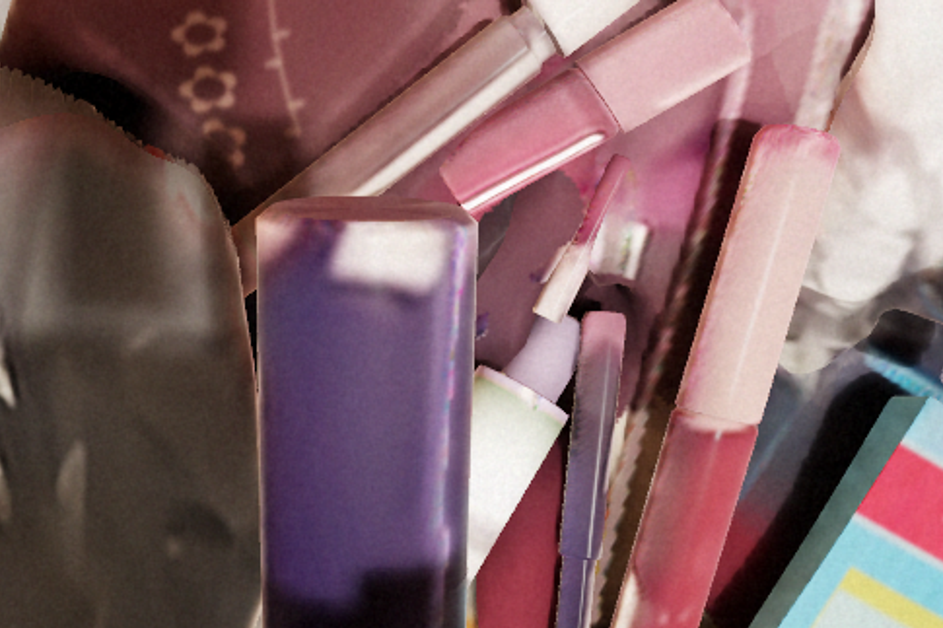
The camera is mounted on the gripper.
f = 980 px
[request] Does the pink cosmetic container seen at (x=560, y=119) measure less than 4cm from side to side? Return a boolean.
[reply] True
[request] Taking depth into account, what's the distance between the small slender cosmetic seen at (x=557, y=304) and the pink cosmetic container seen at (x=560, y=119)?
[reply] I get 4cm.
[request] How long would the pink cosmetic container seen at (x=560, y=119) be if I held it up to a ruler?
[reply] Around 3cm, longest side.
